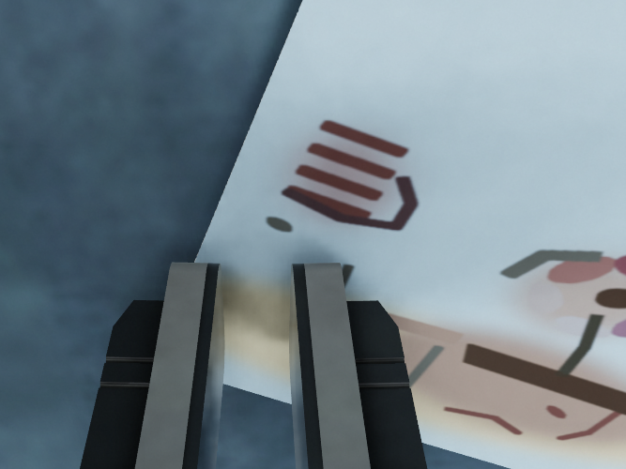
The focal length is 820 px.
How deep is point (469, 397) relative to the fingertips, in the gripper's pointing direction (centimetres)?
=> Estimated 0.7 cm.
Is point (468, 124) on the left or right of the gripper as seen in the photo?
=> Right for point (468, 124).
Checking alignment with point (469, 397): does the arm go left or right?
=> Point (469, 397)? right.
